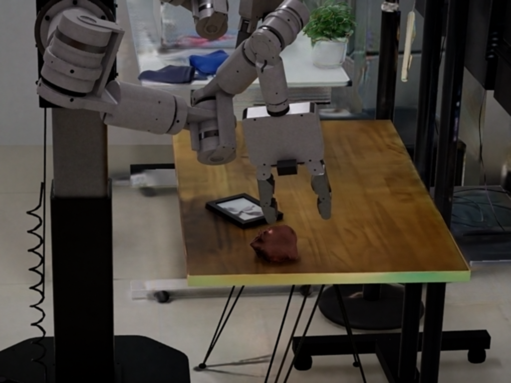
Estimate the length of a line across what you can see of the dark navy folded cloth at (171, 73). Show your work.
Real size ≈ 15.7 cm
Edges: (141, 72), (194, 75)
Size in pixels = sqrt((194 - 141)^2 + (75 - 72)^2) = 53 px
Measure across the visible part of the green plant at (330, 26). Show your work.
Real size ≈ 20.6 cm
Edges: (316, 65), (339, 2)
Size in pixels = sqrt((339 - 316)^2 + (65 - 2)^2) = 67 px
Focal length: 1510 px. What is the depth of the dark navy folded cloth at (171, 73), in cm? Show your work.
Distance from the camera = focal length * real size / size in pixels = 1510 * 15.7 / 53 = 447.3 cm
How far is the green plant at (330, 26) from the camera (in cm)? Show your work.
Distance from the camera = focal length * real size / size in pixels = 1510 * 20.6 / 67 = 464.3 cm
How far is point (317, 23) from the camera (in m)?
4.578
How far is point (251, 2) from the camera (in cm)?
379.5
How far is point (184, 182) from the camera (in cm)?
373.6
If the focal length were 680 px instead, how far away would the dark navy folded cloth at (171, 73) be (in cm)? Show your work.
Distance from the camera = focal length * real size / size in pixels = 680 * 15.7 / 53 = 201.4 cm
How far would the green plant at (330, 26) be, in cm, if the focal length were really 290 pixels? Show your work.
Distance from the camera = focal length * real size / size in pixels = 290 * 20.6 / 67 = 89.2 cm
